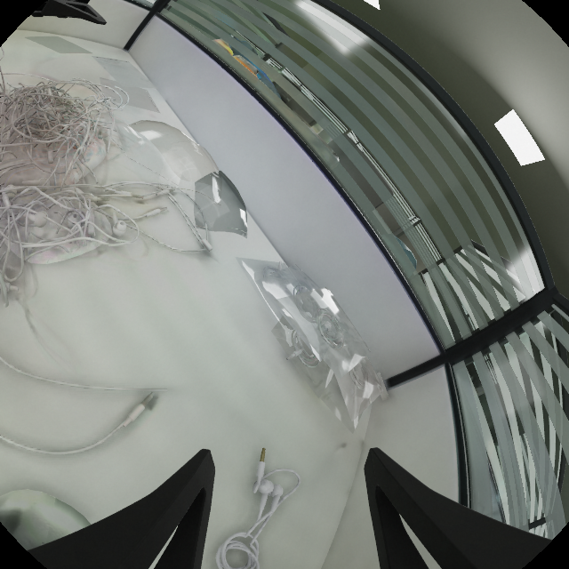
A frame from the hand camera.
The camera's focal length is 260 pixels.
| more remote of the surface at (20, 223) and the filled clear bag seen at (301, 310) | filled clear bag seen at (301, 310) |
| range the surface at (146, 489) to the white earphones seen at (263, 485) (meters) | 0.09 |
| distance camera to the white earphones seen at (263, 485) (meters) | 0.15 |
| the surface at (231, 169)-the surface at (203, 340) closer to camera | surface at (203, 340) |
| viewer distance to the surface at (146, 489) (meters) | 0.11 |
